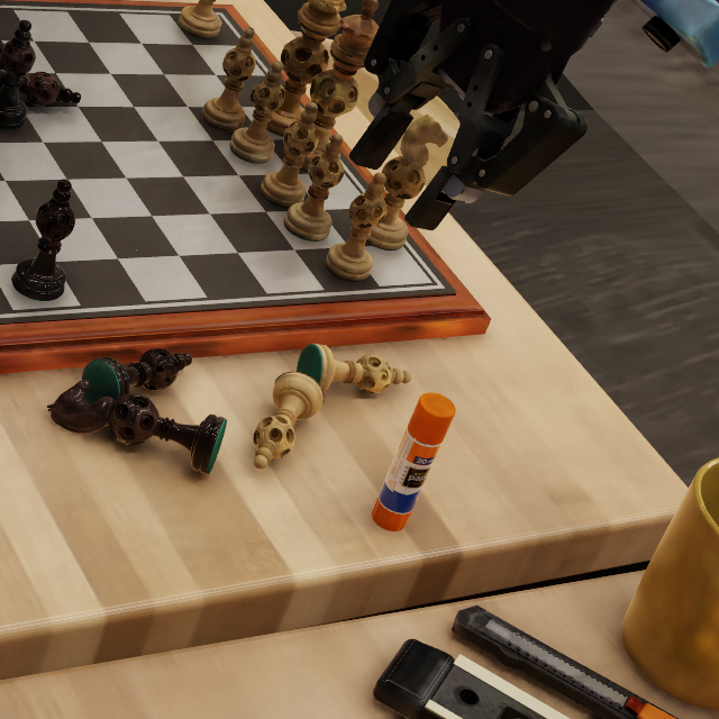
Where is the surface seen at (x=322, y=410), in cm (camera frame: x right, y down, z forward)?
(-2.0, 2.9, 102.3)

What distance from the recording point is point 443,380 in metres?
1.083

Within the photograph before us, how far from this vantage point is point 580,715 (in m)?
0.890

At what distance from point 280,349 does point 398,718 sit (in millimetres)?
274

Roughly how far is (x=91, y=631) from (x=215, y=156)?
40.8 cm

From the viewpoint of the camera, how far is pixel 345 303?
3.540 feet

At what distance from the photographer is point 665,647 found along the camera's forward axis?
909 mm

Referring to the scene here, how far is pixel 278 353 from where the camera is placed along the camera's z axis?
3.454 ft

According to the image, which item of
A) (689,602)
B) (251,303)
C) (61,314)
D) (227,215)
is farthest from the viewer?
(227,215)

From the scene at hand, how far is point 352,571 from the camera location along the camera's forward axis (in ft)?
3.040

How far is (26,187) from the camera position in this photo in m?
1.069

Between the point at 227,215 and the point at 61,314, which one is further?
the point at 227,215

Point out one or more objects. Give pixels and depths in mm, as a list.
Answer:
- pale pawn (278, 184): 1138 mm
- orange glue stick (415, 473): 935 mm

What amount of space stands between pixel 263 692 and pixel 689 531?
222mm

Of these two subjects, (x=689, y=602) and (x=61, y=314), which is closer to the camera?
(x=689, y=602)

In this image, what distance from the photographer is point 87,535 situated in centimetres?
88.4

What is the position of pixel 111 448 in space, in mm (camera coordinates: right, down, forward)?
(-128, 46, 941)

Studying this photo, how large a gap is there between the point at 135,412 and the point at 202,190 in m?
0.237
